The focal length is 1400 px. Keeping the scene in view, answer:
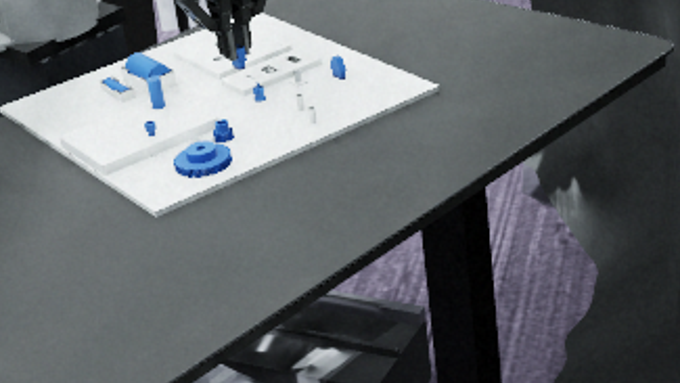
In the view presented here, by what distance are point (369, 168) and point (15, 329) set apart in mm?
409

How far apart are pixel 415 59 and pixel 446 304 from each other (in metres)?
0.398

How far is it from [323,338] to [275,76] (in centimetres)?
72.0

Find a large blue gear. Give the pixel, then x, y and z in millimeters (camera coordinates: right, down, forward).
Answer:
(199,166), at (-149, -27, 1495)

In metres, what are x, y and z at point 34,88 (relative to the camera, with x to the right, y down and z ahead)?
(-0.413, -0.139, 1.895)

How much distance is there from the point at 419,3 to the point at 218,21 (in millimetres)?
386

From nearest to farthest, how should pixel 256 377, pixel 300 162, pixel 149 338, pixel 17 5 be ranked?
1. pixel 149 338
2. pixel 300 162
3. pixel 17 5
4. pixel 256 377

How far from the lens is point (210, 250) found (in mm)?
1372

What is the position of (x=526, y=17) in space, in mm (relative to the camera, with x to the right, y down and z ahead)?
(238, -222, 1788)

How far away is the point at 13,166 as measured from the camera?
1586 mm

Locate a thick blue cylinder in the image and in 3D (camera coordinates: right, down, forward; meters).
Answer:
(149,68), at (-0.230, -0.149, 1.692)

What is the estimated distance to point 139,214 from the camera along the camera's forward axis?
145.2cm

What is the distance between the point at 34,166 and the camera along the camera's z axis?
1580 millimetres

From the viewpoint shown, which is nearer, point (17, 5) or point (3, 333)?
point (3, 333)

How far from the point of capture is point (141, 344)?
1243mm

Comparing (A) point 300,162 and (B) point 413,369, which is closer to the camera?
(A) point 300,162

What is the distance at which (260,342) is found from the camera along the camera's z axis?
2.327m

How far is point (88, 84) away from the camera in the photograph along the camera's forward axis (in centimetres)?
174.9

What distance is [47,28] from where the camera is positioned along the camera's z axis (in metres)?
1.865
